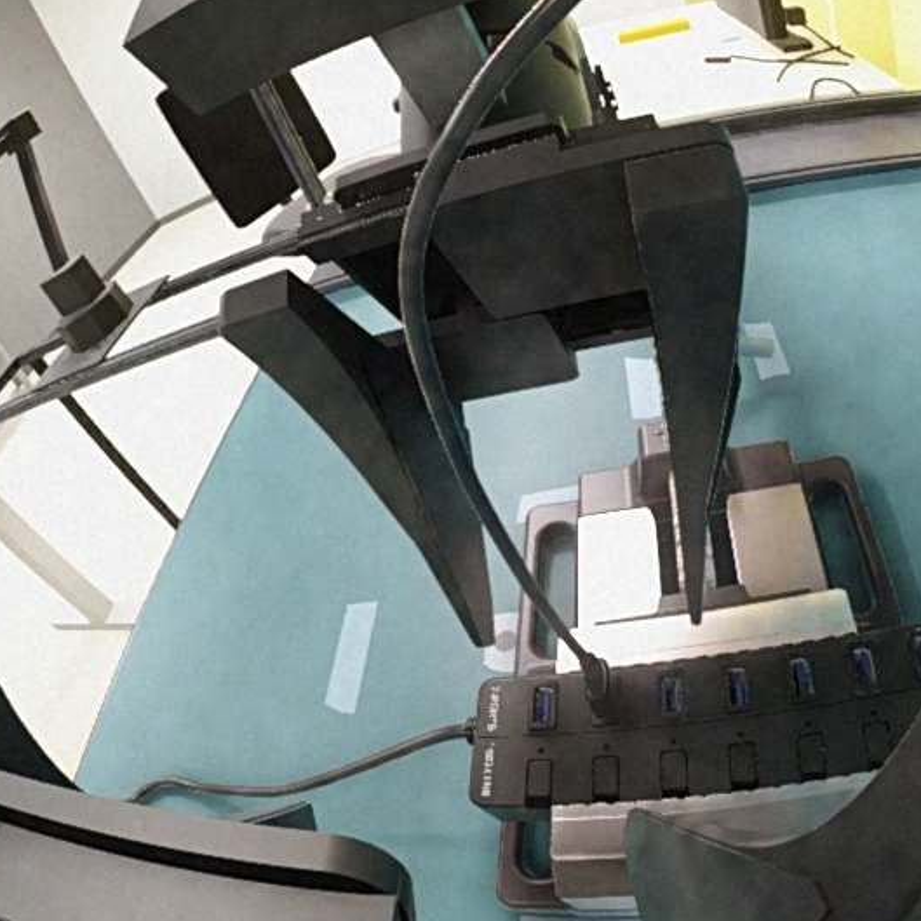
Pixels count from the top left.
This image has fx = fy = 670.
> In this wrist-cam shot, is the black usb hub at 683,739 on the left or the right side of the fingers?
right
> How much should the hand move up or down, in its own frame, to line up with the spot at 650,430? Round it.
up 5 centimeters
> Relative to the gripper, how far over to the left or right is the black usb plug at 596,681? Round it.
right 4 centimeters
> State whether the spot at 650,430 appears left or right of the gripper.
right
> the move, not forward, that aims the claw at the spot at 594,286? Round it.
right 3 centimeters, up 12 centimeters
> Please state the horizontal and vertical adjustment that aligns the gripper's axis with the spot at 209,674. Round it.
left 15 centimeters, down 10 centimeters
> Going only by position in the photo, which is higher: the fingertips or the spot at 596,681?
the spot at 596,681
